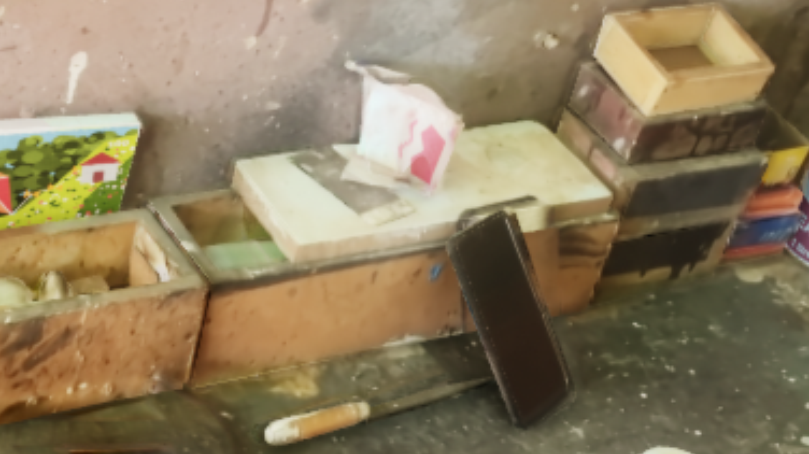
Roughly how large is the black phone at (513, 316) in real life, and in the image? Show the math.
True size ≈ 17.4 cm
Edges: (477, 221), (551, 416)
Apparent size = √((551 − 477)² + (416 − 221)²) = 209 px
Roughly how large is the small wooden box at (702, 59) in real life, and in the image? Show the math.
True size ≈ 13.5 cm
Edges: (607, 70), (765, 52)
Apparent size = √((765 − 607)² + (70 − 52)²) = 159 px
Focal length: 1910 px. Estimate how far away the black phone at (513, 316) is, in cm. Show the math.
Depth = focal length × true size ÷ apparent size = 1910 × 17.4 ÷ 209 = 159.0 cm
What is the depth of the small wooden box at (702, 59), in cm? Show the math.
Depth = focal length × true size ÷ apparent size = 1910 × 13.5 ÷ 159 = 162.2 cm
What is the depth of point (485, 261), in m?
1.524
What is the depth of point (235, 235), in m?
1.578
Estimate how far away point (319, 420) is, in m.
1.486
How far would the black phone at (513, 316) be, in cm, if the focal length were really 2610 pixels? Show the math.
Depth = focal length × true size ÷ apparent size = 2610 × 17.4 ÷ 209 = 217.3 cm
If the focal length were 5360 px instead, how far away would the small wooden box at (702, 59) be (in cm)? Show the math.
Depth = focal length × true size ÷ apparent size = 5360 × 13.5 ÷ 159 = 455.1 cm
